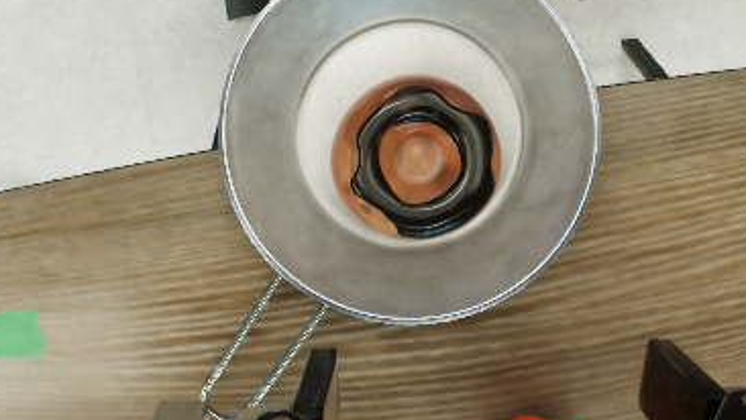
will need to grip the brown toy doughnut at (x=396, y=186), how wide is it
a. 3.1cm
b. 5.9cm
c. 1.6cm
b. 5.9cm
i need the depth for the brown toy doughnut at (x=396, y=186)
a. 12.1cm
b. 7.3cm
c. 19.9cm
c. 19.9cm
